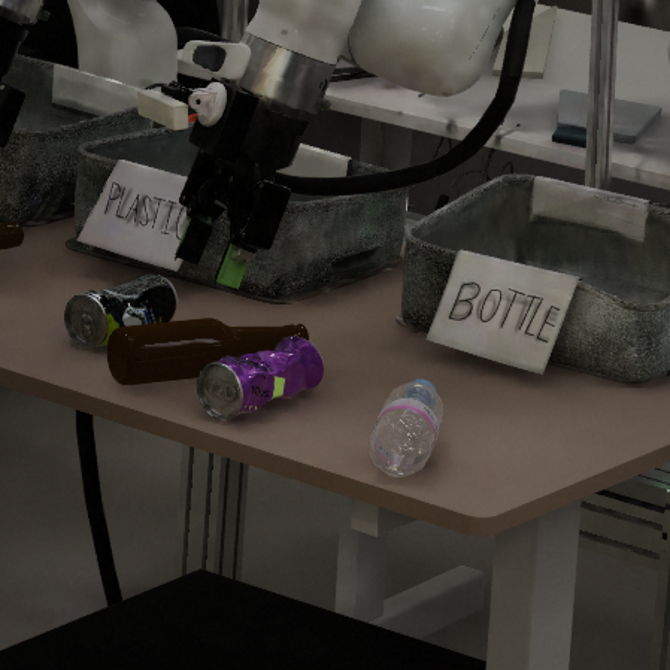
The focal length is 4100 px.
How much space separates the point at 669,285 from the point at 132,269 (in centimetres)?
53.4

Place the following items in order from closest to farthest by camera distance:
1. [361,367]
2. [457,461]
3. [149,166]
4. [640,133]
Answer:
[457,461] < [361,367] < [149,166] < [640,133]

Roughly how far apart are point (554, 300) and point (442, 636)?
1.816 meters

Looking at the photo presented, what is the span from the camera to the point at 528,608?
12.400 ft

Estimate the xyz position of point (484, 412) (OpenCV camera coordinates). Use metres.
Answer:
(0.135, 0.070, 3.717)

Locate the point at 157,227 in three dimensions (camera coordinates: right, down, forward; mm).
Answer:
(-174, -105, 4016)

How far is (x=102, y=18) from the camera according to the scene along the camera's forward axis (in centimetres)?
453.6

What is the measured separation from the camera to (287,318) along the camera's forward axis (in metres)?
3.954

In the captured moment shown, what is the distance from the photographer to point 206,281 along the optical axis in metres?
4.033

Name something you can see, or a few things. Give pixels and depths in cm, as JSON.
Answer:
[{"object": "violet can", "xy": [236, 376], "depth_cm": 363.2}, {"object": "white paper", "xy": [488, 296], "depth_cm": 385.0}, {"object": "grey basket", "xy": [631, 293], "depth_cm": 403.3}]

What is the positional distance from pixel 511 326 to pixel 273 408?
0.879 feet

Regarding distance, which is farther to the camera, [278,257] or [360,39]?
[278,257]

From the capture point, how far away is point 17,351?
150.11 inches

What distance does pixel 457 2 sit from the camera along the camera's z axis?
12.097 ft

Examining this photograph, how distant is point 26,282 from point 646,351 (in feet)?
2.085

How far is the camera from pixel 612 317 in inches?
149.62

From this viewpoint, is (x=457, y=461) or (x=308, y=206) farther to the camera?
(x=308, y=206)

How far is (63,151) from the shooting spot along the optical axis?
13.799 ft
